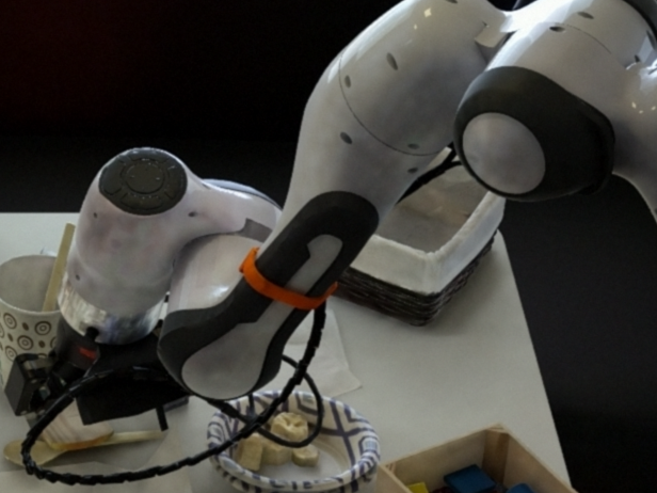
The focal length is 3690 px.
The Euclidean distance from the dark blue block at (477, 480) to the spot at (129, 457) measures 31 cm.
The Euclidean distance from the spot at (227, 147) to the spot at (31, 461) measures 113 cm.
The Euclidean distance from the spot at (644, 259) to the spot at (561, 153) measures 132 cm.
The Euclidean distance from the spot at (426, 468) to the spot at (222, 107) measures 97 cm.
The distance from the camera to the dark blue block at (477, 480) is 322 cm.
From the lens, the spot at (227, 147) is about 409 cm away.
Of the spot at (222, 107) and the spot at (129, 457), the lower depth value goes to the spot at (129, 457).
